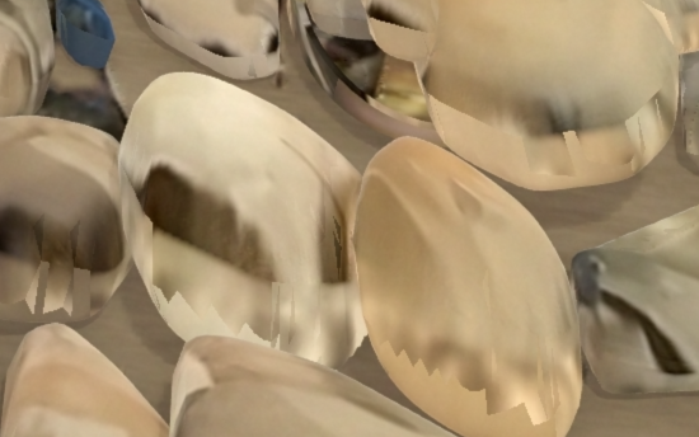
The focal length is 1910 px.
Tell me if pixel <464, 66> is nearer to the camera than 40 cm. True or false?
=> false
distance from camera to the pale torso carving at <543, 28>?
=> 102.5 cm
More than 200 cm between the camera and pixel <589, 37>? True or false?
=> false
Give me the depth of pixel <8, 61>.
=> 102.1 cm
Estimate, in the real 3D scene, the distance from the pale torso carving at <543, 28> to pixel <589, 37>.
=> 2.5 cm
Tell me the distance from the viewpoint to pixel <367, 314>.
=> 93.4 cm
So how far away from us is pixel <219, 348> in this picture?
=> 89.6 cm
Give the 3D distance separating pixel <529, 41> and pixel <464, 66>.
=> 3.9 cm
